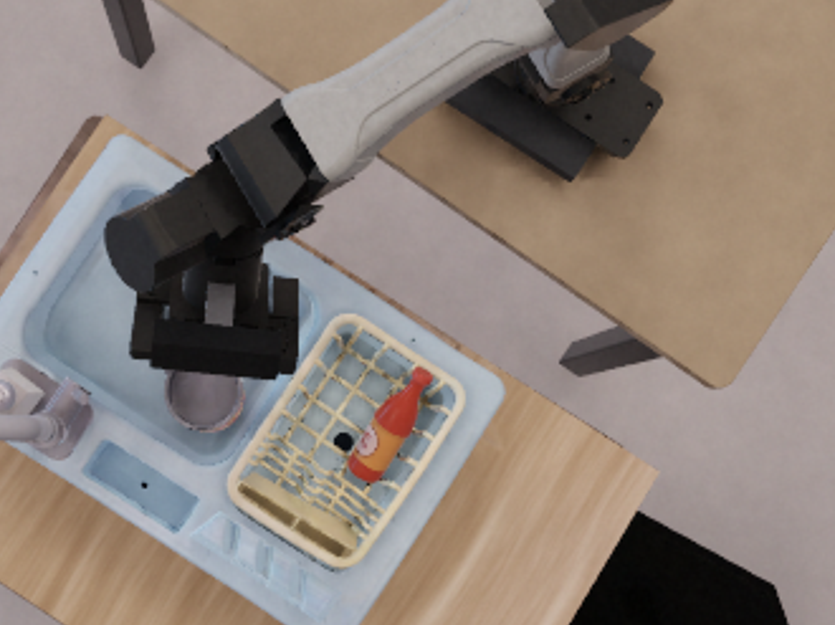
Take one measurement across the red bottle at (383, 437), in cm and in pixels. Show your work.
True size ≈ 10.8 cm
Edge pixels: (361, 478), (423, 369)
Size in the image = √((423 - 361)² + (478 - 369)²) = 125 px
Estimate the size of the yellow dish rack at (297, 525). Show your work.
True size ≈ 18.4 cm
Edge pixels: (283, 536), (408, 349)
Size in the image = √((408 - 283)² + (536 - 349)²) = 225 px
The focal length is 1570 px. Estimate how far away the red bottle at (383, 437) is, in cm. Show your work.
Depth = focal length × true size / size in the image = 1570 × 10.8 / 125 = 135.6 cm
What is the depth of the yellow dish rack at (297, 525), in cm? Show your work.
Depth = focal length × true size / size in the image = 1570 × 18.4 / 225 = 128.4 cm
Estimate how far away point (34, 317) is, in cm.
131.9
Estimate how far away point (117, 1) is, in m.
1.810
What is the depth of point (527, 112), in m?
1.424
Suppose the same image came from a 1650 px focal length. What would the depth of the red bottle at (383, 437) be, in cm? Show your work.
Depth = focal length × true size / size in the image = 1650 × 10.8 / 125 = 142.6 cm
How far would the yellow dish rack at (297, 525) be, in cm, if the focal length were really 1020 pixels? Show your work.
Depth = focal length × true size / size in the image = 1020 × 18.4 / 225 = 83.4 cm
